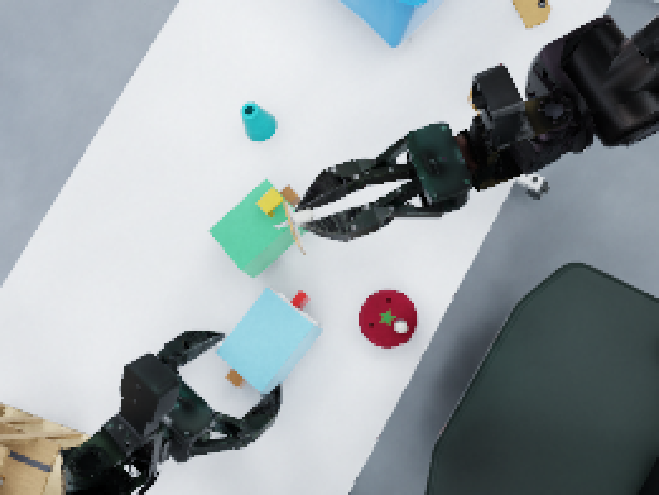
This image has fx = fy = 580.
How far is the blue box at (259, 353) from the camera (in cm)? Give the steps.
Real size ≈ 14.1 cm
Opposite edges: (234, 385), (305, 295)
Size in pixels = sqrt((305 - 234)^2 + (385 - 295)^2) = 115 px
Distance = focal length * real size / size in pixels = 580 * 14.1 / 115 = 71.1 cm
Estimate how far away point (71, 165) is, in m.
1.852
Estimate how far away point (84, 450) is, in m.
0.528
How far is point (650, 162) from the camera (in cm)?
148.0
